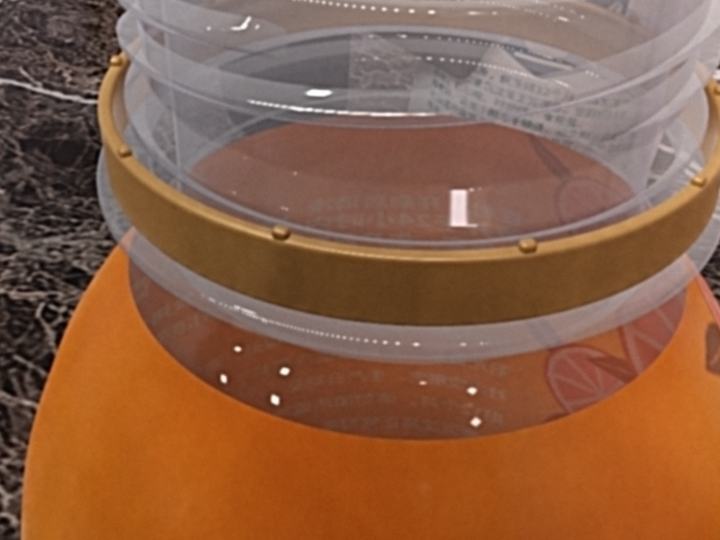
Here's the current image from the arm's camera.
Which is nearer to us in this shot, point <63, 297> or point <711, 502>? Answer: point <711, 502>
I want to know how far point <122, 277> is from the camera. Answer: 67 mm
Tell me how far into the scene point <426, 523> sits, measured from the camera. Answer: 54 mm
